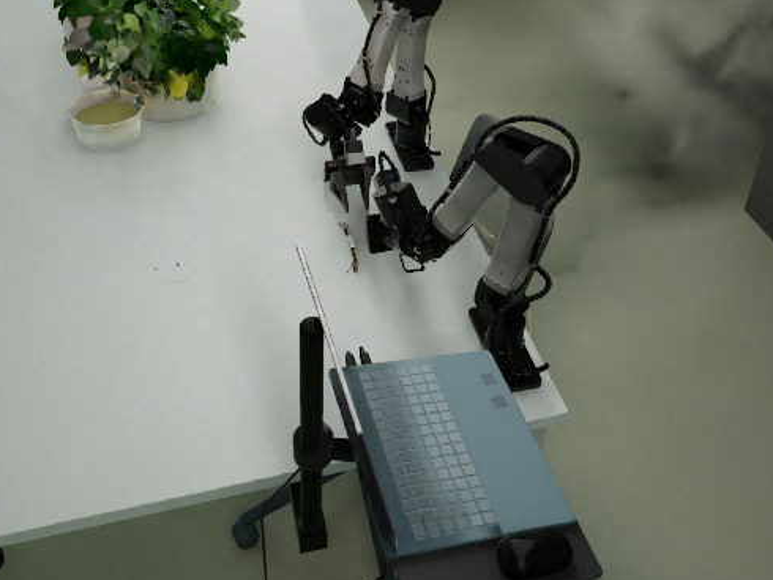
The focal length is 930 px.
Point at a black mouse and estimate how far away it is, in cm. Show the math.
Position in the image: (543, 550)
Endpoints: (497, 562), (572, 547)
Size in the image = √((572 - 497)² + (562 - 547)²) = 76 px
Real size ≈ 9.4 cm
Depth = focal length × real size / size in the image = 930 × 9.4 / 76 = 115.0 cm
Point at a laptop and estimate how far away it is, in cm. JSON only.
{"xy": [447, 486], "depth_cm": 118.2}
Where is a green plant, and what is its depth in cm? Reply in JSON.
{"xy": [190, 35], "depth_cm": 201.3}
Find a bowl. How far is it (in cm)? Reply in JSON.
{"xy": [115, 133], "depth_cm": 202.7}
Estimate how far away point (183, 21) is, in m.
2.02
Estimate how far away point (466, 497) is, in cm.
117.2
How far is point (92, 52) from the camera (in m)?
2.02
